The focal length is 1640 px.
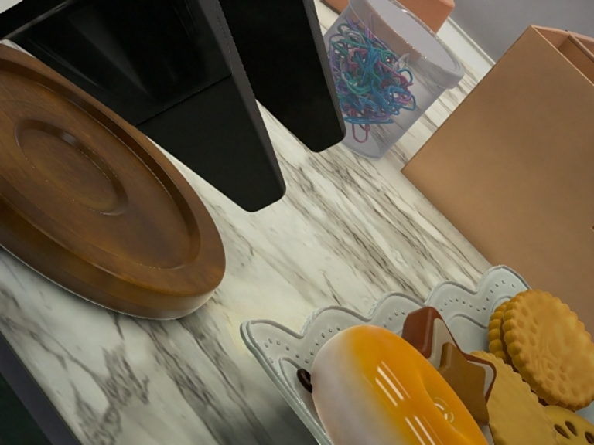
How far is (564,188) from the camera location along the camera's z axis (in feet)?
2.36

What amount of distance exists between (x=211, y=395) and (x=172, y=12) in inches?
4.63

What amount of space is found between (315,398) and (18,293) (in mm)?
83

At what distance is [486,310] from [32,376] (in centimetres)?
25.2

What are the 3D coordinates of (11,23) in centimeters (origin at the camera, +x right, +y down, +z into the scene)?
(-6.4, -4.5, 36.9)

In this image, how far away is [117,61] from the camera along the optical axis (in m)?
0.39

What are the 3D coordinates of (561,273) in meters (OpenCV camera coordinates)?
(0.117, 0.022, 0.722)

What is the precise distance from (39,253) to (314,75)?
96 millimetres

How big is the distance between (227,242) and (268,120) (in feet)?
0.47

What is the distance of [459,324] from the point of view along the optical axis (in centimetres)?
58.1

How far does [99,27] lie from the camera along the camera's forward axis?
0.39 m

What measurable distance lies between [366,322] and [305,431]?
0.05 meters

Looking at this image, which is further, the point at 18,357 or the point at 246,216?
the point at 246,216

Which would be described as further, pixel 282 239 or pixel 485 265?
pixel 485 265

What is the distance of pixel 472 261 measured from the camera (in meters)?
0.72

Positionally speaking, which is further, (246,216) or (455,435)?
(246,216)

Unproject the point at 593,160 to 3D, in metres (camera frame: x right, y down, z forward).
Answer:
(0.129, -0.027, 0.714)

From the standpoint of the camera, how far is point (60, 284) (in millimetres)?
436

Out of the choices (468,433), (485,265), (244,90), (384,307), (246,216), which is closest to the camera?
(244,90)

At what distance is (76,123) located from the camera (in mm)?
509

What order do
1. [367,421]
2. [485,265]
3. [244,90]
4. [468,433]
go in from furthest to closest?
1. [485,265]
2. [468,433]
3. [367,421]
4. [244,90]

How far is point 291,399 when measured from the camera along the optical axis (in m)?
0.42

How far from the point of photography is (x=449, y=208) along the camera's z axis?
0.74 m
